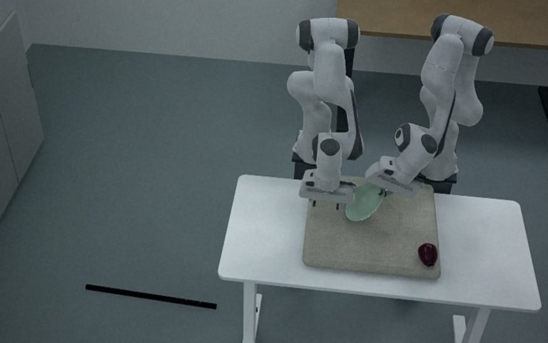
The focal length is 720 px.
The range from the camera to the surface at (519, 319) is 329cm.
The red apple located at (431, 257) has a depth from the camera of 245cm.
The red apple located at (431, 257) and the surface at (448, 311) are 97cm apart.
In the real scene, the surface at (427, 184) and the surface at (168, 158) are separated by 169cm, point to point.
